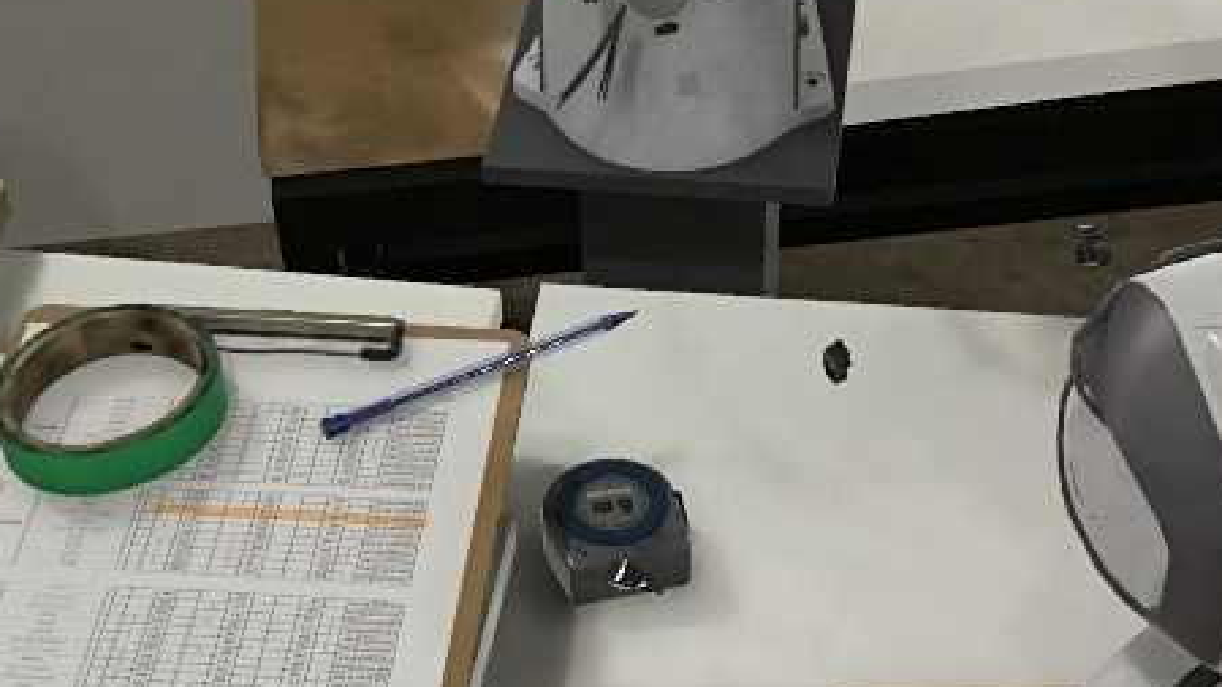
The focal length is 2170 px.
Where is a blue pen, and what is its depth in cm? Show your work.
Pixel: (346, 419)
Edges: (320, 431), (637, 314)
Size in the image = sqrt((637 - 320)^2 + (431 - 314)^2) = 338 px
True size: about 14.6 cm
Distance from the camera = focal length * true size / size in the image = 2170 * 14.6 / 338 = 93.7 cm
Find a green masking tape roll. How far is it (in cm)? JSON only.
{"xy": [85, 465], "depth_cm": 85.3}
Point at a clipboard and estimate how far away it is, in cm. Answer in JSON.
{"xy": [188, 628], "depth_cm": 82.0}
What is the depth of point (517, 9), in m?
1.608
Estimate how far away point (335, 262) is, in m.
1.549
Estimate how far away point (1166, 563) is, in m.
0.566
